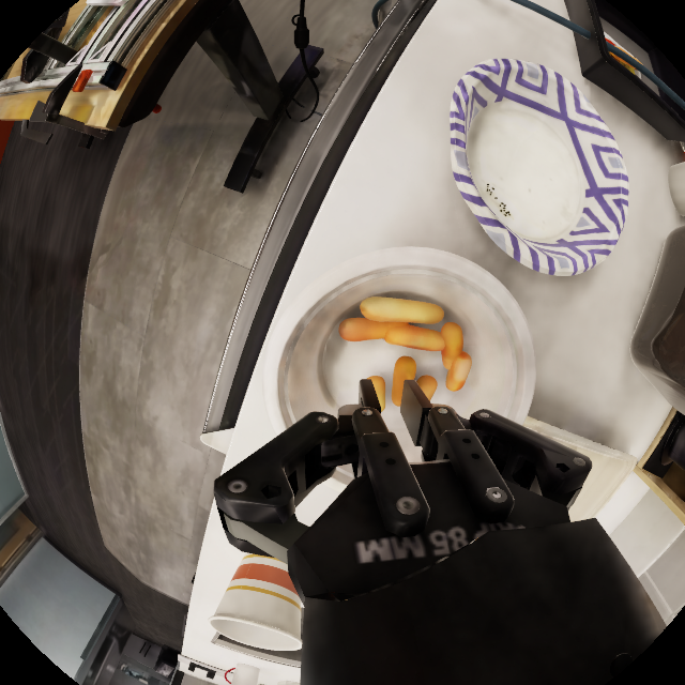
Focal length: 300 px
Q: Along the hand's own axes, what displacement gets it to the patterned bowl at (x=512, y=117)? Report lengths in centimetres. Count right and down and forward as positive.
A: 9.9, -19.2, 2.8
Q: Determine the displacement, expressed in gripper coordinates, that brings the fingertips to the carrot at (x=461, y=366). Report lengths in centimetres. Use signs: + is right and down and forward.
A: 5.4, -1.0, 1.7
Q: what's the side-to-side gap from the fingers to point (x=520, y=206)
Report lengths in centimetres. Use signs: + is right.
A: 10.1
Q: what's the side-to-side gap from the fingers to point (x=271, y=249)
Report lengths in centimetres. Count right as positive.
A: -8.1
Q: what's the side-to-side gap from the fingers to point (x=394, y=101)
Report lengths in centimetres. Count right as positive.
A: 1.2
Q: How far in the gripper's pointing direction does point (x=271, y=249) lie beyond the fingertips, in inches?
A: 3.9
